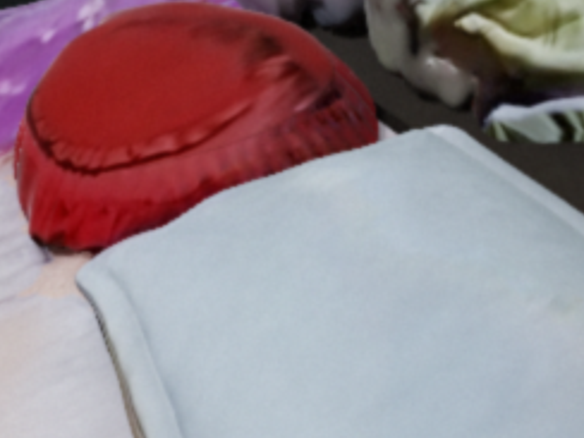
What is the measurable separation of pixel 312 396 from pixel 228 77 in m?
0.362

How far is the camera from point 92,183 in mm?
483

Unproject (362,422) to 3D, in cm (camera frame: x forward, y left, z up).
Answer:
(22.5, -3.3, -9.2)

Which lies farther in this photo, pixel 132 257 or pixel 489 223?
pixel 132 257

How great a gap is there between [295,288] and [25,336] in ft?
0.776

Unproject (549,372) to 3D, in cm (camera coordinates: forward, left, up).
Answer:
(22.6, -12.4, -7.3)

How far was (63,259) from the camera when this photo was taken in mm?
500

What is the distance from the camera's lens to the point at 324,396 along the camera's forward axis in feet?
0.797

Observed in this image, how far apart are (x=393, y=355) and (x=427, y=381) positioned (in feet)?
0.069

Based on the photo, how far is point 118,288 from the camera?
0.418 m

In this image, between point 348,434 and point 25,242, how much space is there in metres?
0.402

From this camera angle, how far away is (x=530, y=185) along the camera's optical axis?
0.422 metres

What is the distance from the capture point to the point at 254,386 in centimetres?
26.6

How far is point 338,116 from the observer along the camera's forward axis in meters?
0.537

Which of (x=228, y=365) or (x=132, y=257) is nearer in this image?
(x=228, y=365)

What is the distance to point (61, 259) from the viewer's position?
1.646ft
